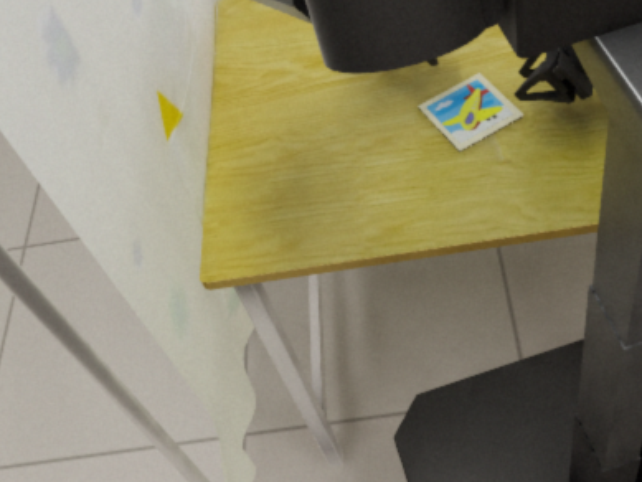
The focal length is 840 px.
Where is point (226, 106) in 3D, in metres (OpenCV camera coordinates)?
(-0.145, -0.208, 1.298)

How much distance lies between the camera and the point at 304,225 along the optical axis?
113.0cm

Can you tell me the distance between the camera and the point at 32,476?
183.8 centimetres

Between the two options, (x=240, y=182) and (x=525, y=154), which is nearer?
(x=525, y=154)

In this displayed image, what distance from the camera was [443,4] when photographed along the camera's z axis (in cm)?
52.0

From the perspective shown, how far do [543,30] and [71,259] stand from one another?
71.16 inches

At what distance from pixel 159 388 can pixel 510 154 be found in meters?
1.083

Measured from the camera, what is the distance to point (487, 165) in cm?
112.5

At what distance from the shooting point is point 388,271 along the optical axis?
1951 mm

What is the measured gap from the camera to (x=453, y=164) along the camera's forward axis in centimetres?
113.9

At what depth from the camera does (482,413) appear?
4.721ft

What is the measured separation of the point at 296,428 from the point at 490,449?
1.652 ft

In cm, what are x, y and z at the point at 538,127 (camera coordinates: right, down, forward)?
(30.4, -15.8, 114.5)

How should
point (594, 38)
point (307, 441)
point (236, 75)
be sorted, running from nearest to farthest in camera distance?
1. point (594, 38)
2. point (236, 75)
3. point (307, 441)

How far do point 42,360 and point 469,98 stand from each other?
1.281 m

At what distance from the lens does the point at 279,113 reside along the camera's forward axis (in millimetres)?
1266

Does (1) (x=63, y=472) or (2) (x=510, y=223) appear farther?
(1) (x=63, y=472)
